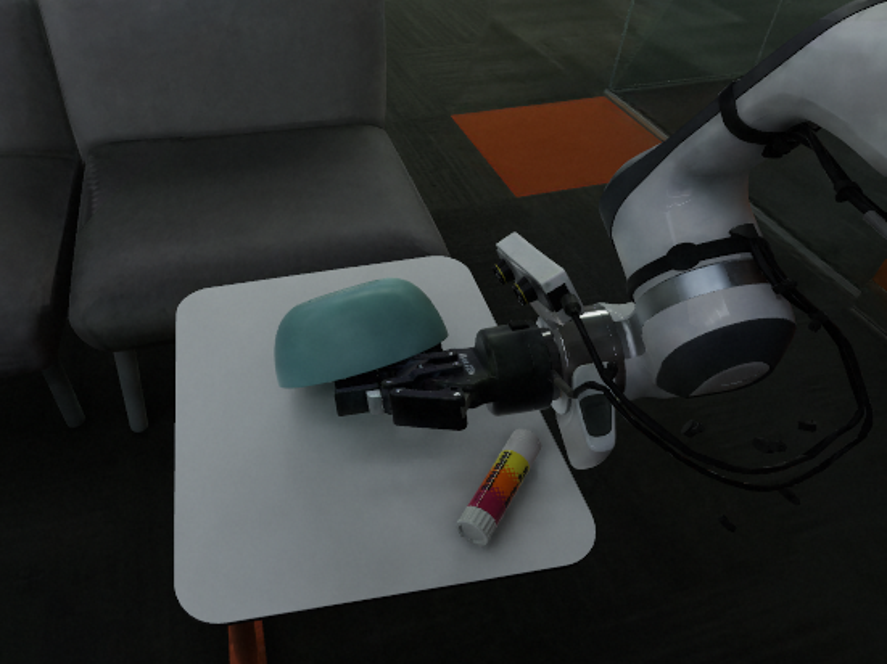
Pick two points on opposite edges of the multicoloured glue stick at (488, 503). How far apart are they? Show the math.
Real span ≈ 9.1 cm
Edges: (466, 541), (519, 453)
Span in pixels = √((519 − 466)² + (541 − 453)²) = 103 px
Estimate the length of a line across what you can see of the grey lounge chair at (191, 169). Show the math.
Real span ≈ 68.6 cm
Edges: (80, 195), (384, 124)
Span in pixels = √((384 − 80)² + (195 − 124)²) = 312 px
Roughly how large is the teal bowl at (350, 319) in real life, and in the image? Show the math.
Real span ≈ 15.2 cm
Edges: (273, 355), (434, 306)
Span in pixels = √((434 − 273)² + (355 − 306)²) = 168 px
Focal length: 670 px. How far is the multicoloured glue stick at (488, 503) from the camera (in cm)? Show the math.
Distance = focal length × real span ÷ span in pixels = 670 × 9.1 ÷ 103 = 59.2 cm
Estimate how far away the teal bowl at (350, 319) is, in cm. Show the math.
Distance = focal length × real span ÷ span in pixels = 670 × 15.2 ÷ 168 = 60.6 cm
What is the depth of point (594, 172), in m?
2.21
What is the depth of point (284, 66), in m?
1.44
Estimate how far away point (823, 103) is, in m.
0.33
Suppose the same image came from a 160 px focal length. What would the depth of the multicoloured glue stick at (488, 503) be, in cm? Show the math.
Distance = focal length × real span ÷ span in pixels = 160 × 9.1 ÷ 103 = 14.1 cm
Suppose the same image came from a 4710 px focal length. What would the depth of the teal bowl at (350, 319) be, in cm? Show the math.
Distance = focal length × real span ÷ span in pixels = 4710 × 15.2 ÷ 168 = 426.1 cm
